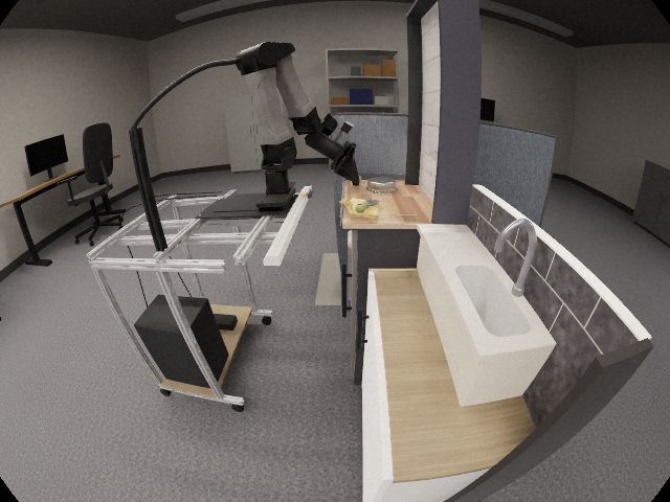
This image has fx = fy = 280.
Query: Please tell me the depth of the surface at (152, 425) as seen from the camera. I need it in millimeters. Just the number.
Result: 682
Query: Camera-wise, the surface at (422, 212) or the silver metal pot at pixel (386, 186), which is closer?
Result: surface at (422, 212)
Query: What distance separates the surface at (165, 306) from the camera? I need it in millimeters. Just the number.
Result: 733
Query: Tell me how far into the scene the surface at (282, 182) sits, measured from the camera. I need it in millimeters. Just the number.
Result: 702
Query: Checking: how far is the surface at (173, 344) from my camera right now? I need it in millimeters. Just the number.
Result: 669
Query: What's the as-the-crow-flies distance from the surface at (135, 385) to the silver metal pot at pixel (386, 186)? I need it in millimeters. Just the number.
Result: 1189
Query: Less than 330mm from the camera: is that where the surface at (281, 410) is? Yes or no?
Result: No
